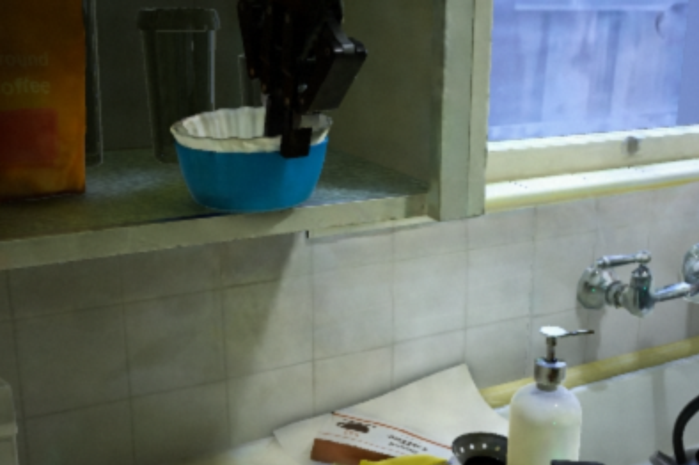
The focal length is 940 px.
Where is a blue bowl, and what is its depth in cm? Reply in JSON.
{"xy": [268, 171], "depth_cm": 70.0}
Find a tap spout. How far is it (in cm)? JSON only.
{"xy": [698, 268], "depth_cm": 129.3}
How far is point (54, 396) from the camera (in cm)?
98.6
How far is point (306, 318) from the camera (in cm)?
112.2
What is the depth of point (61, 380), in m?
0.985
